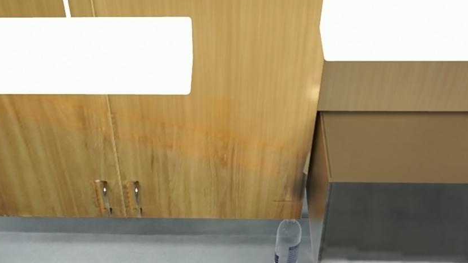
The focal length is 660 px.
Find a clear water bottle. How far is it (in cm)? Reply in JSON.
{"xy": [287, 234], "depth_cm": 199.1}
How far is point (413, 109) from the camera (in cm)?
140.0
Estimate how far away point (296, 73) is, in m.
1.346
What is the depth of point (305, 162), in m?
1.537
